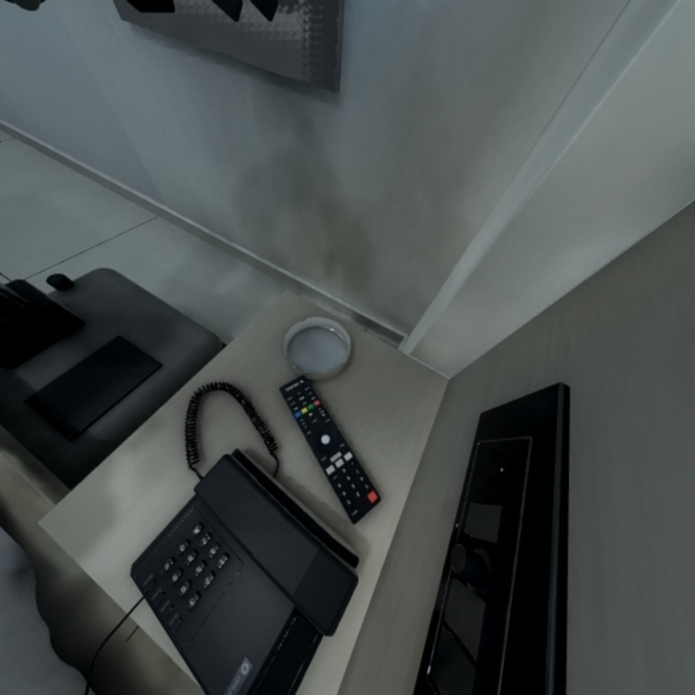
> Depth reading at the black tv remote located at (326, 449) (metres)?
0.305 meters
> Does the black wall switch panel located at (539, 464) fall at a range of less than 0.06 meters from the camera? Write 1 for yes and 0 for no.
0
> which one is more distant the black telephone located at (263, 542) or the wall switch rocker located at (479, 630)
The black telephone
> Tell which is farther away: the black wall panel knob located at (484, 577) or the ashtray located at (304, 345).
The ashtray
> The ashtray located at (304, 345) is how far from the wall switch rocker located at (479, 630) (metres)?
0.359 meters
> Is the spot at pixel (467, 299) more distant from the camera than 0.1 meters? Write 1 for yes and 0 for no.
1
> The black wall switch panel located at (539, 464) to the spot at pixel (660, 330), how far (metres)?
0.099 meters
